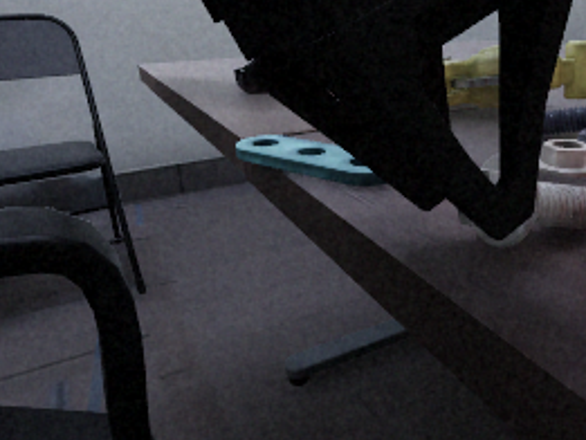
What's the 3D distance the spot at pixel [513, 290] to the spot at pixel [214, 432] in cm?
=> Approx. 98.4 cm
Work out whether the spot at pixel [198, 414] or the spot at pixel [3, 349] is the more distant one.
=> The spot at pixel [3, 349]
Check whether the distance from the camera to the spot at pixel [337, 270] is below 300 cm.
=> Yes
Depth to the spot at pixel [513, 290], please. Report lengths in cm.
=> Approx. 13.7 cm
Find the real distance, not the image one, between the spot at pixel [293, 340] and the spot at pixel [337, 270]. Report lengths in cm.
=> Approx. 36.8 cm
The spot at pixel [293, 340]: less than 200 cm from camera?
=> Yes
